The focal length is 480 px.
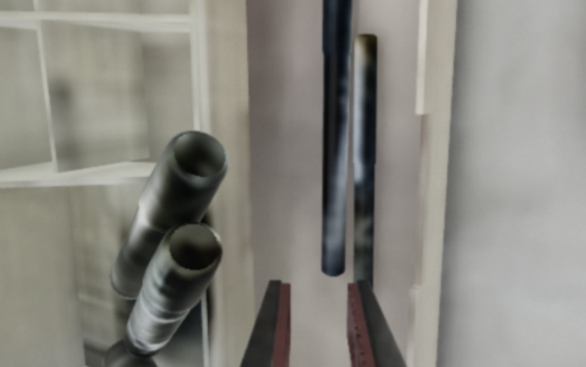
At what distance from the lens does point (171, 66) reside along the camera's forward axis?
0.18 m

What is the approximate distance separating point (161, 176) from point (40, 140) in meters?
0.11

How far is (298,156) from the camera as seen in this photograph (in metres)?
0.20

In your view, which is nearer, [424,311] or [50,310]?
[424,311]

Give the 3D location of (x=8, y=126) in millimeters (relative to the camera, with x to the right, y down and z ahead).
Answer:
(-114, -23, 197)

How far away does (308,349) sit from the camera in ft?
0.71

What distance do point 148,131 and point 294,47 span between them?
0.218 ft

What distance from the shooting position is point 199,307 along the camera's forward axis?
19.9 cm

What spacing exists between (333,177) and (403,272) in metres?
0.04

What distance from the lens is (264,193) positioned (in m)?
0.21

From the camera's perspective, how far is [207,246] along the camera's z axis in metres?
0.13

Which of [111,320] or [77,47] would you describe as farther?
[111,320]

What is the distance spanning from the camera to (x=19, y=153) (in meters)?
0.20

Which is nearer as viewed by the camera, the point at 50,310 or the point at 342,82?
the point at 342,82

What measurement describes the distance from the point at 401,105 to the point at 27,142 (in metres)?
0.15

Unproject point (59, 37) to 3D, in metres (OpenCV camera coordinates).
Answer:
(-0.076, -0.047, 0.157)

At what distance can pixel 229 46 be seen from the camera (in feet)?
0.52

